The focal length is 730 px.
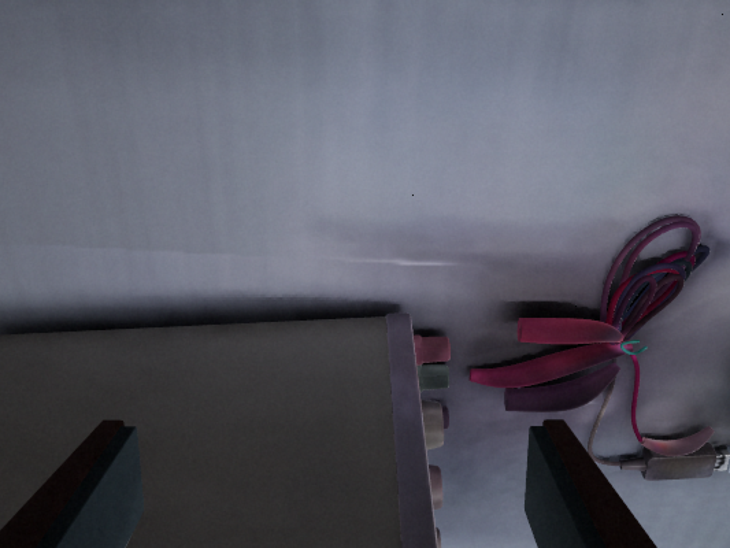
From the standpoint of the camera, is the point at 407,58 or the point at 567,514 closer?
the point at 567,514

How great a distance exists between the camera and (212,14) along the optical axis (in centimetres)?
27.3

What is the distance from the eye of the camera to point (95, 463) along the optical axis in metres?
0.13

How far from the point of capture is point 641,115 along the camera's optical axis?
297mm

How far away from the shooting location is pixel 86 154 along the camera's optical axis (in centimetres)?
30.2

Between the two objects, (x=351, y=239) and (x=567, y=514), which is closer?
(x=567, y=514)

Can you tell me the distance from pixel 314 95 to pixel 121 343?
0.464ft

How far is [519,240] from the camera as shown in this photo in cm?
32.8

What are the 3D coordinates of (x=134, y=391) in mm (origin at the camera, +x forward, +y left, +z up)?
(303, 95, -48)

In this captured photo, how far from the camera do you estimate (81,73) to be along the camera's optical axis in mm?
284

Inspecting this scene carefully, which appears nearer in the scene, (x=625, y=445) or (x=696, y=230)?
(x=696, y=230)

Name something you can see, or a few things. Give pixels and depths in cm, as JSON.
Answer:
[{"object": "usb connector", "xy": [648, 462], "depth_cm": 39.1}]

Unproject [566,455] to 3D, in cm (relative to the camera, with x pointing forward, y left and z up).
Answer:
(13.3, -3.7, -3.3)

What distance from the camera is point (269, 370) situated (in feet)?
1.02

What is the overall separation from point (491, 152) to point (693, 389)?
17.6 centimetres

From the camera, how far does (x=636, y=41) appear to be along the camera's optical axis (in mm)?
281

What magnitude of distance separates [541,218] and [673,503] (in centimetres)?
21.3

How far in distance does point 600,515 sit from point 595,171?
22.0cm
